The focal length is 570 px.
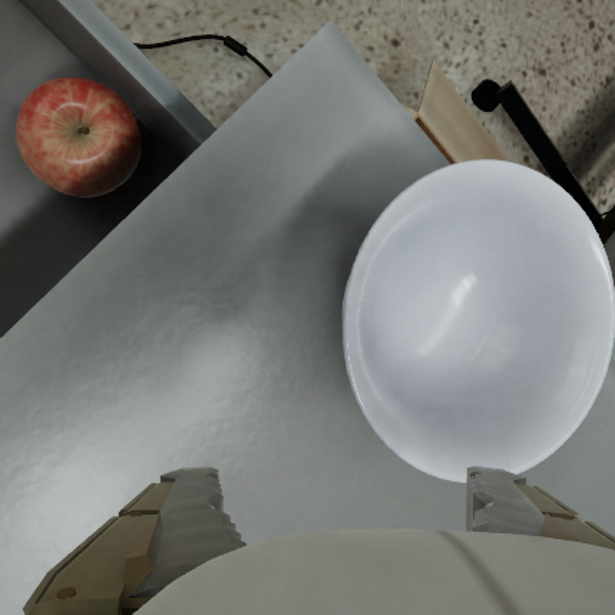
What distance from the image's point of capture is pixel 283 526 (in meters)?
0.26

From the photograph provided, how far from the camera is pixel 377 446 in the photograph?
0.903ft

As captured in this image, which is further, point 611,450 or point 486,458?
point 611,450

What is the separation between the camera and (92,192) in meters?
0.39

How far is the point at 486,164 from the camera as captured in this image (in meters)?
0.21

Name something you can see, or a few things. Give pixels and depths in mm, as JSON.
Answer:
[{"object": "white bowl", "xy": [460, 324], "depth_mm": 272}, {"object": "red apple", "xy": [56, 136], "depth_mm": 360}]

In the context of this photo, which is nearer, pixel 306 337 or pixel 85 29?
pixel 306 337

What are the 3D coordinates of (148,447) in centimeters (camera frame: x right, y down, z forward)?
(-6.6, 5.8, 24.0)

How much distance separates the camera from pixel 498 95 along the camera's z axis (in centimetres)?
111.2

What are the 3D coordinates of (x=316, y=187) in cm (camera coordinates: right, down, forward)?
(0.4, -5.5, 25.5)

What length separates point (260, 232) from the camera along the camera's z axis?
0.25m

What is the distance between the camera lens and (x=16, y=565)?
227 mm

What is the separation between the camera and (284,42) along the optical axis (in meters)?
1.04

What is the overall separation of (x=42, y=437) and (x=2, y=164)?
271 millimetres

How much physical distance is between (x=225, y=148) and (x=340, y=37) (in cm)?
7.5

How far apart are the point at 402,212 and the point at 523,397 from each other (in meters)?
0.10

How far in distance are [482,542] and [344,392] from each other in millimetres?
217

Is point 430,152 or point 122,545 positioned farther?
point 430,152
